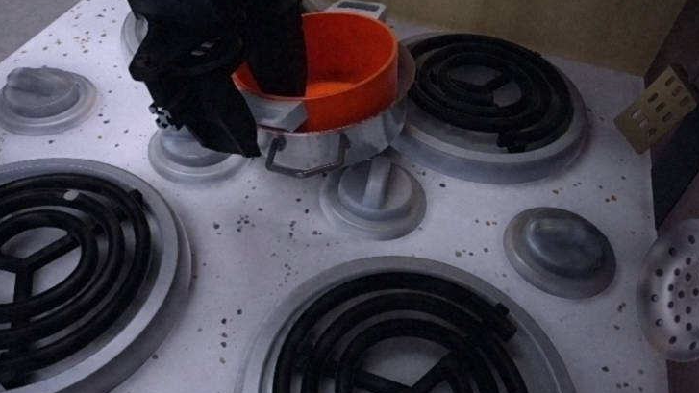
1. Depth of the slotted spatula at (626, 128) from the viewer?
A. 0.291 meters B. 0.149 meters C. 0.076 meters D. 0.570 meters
A. 0.291 meters
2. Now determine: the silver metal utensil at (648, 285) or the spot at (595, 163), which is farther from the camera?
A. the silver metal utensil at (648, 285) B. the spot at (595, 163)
B. the spot at (595, 163)
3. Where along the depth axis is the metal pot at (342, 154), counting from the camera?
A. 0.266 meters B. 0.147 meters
A. 0.266 meters
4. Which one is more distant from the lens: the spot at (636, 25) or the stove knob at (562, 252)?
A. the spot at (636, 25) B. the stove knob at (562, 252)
A. the spot at (636, 25)
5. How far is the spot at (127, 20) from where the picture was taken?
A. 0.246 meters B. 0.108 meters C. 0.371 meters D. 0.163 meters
C. 0.371 meters
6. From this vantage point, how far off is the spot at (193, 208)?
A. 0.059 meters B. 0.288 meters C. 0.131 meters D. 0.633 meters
B. 0.288 meters
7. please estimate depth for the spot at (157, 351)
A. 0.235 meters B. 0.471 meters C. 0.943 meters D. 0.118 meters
A. 0.235 meters
